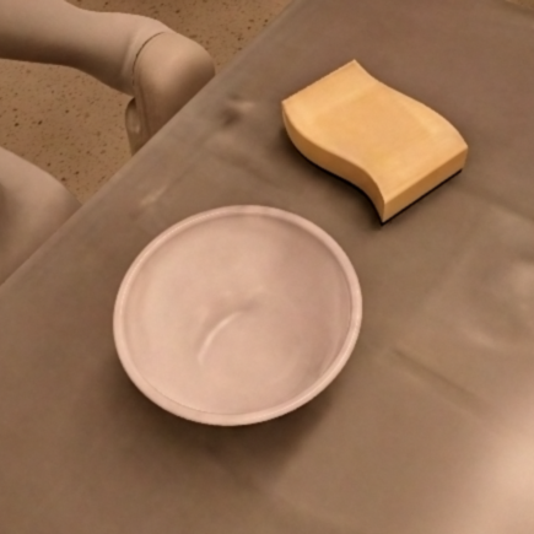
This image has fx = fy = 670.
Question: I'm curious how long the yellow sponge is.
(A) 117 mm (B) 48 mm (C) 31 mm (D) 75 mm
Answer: A

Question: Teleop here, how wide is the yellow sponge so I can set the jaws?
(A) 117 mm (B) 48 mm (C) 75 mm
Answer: C

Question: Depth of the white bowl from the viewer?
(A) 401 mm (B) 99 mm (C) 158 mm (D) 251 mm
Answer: A

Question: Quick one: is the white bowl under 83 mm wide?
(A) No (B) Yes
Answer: A

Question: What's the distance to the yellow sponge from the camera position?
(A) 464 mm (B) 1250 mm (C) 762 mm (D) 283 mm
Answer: A

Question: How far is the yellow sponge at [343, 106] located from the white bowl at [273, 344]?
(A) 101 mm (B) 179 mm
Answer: B

